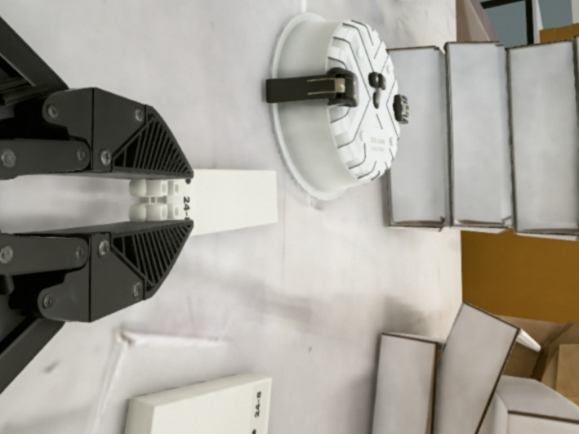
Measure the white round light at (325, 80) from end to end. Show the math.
Physical size ≈ 14.9 cm
Edges: (298, 14), (367, 182)
Size in the image = √((367 − 298)² + (182 − 14)²) = 182 px
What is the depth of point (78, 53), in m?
0.21
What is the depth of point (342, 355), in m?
0.41
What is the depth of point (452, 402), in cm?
42.2
